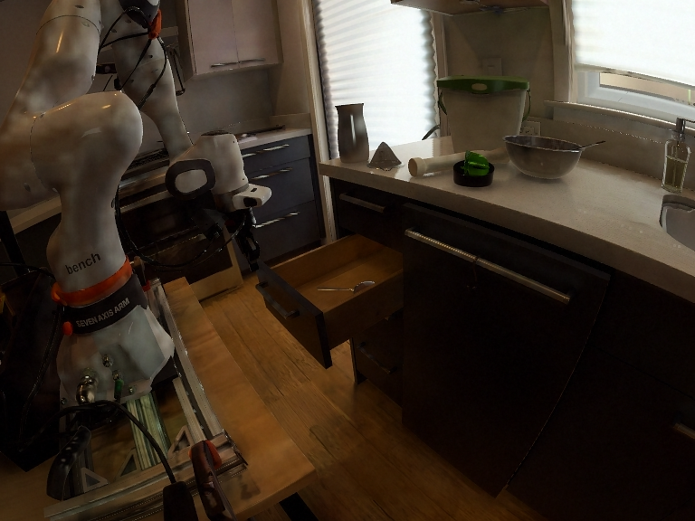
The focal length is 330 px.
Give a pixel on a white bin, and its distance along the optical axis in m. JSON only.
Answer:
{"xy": [465, 99], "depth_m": 0.773}

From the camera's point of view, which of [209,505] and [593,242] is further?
[593,242]

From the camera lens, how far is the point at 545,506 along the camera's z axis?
0.618m

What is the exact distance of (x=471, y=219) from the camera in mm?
816

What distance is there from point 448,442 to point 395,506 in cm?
29.1

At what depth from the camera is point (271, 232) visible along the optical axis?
84.31 inches

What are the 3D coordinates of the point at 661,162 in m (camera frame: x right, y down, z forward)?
(0.886, -0.277, 0.606)

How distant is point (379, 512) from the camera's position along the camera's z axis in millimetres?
830

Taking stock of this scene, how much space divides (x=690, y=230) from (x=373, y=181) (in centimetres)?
83.1

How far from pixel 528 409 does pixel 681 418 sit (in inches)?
12.32

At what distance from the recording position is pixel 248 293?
204.7cm

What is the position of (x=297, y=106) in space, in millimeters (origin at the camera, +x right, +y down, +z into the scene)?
(-353, -1084, 2137)

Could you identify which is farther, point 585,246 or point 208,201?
point 208,201

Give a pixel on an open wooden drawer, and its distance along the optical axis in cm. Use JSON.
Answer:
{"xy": [359, 311], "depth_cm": 73.0}

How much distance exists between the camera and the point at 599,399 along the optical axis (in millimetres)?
445

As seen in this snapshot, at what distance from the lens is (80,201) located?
28.5cm

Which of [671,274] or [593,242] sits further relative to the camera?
[593,242]

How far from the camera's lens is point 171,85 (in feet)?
1.758

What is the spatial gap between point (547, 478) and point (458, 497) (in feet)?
1.161
